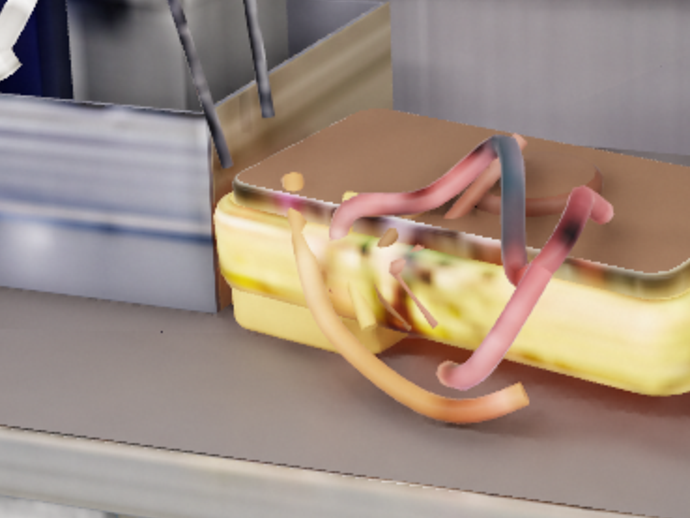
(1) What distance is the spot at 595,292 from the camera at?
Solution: 28.8 inches
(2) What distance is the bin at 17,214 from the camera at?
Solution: 34.1 inches
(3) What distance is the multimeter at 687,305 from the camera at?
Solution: 28.3 inches
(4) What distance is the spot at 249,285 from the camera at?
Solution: 32.1 inches
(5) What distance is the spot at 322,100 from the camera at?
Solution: 35.6 inches
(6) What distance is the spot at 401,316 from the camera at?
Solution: 30.6 inches
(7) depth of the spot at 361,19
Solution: 36.6 inches
